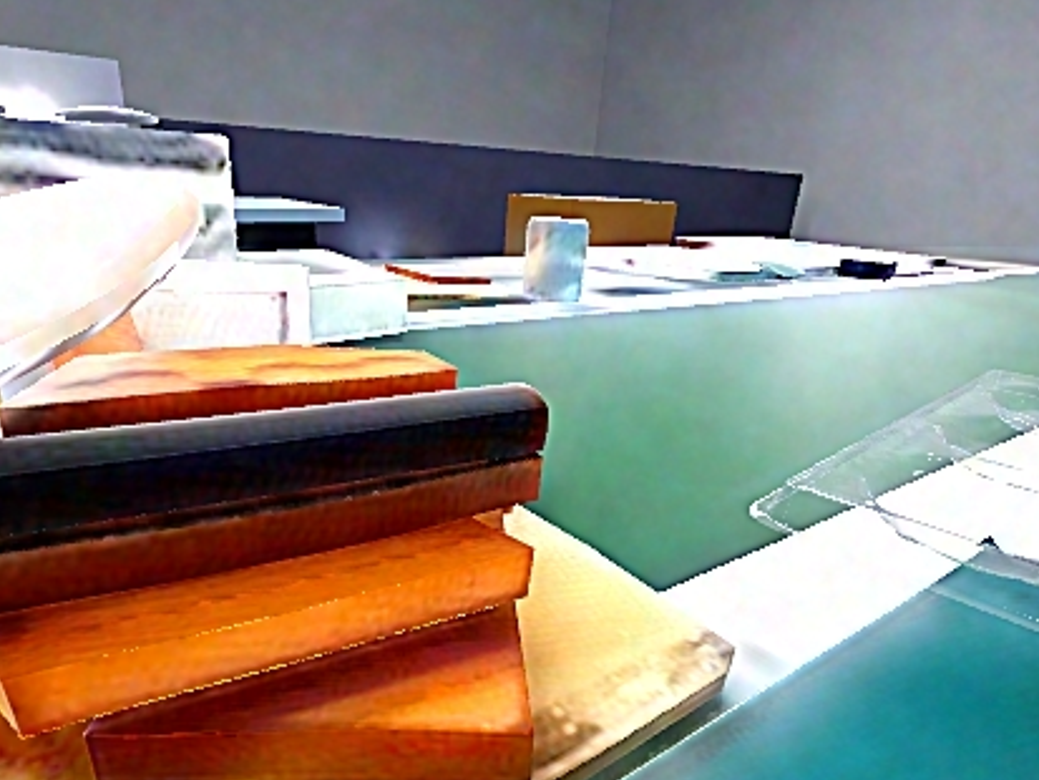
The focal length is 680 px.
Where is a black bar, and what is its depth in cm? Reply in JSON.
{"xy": [240, 461], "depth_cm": 13.6}
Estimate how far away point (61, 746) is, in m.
0.137
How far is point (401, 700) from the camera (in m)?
0.130
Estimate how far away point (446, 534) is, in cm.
15.9
